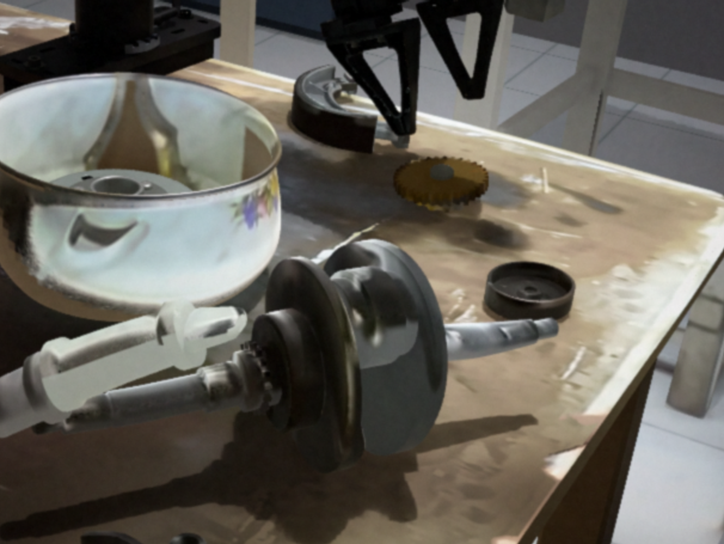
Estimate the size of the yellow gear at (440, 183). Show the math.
Real size ≈ 6.5 cm
Edge pixels: (393, 176), (487, 190)
Size in pixels = √((487 − 393)² + (190 − 176)²) = 95 px
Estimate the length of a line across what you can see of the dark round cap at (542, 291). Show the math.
Real size ≈ 5.2 cm
Edge pixels: (485, 288), (574, 293)
Size in pixels = √((574 − 485)² + (293 − 288)²) = 89 px
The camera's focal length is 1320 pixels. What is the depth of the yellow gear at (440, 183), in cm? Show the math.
Depth = focal length × real size ÷ size in pixels = 1320 × 6.5 ÷ 95 = 90.3 cm
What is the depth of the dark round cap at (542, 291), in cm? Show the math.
Depth = focal length × real size ÷ size in pixels = 1320 × 5.2 ÷ 89 = 77.1 cm
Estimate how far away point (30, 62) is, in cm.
99.7
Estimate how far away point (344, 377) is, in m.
0.576
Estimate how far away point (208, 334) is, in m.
0.423
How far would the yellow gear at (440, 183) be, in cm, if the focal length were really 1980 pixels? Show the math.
Depth = focal length × real size ÷ size in pixels = 1980 × 6.5 ÷ 95 = 135.5 cm
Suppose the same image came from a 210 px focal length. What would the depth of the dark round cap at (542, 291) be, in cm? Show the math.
Depth = focal length × real size ÷ size in pixels = 210 × 5.2 ÷ 89 = 12.3 cm
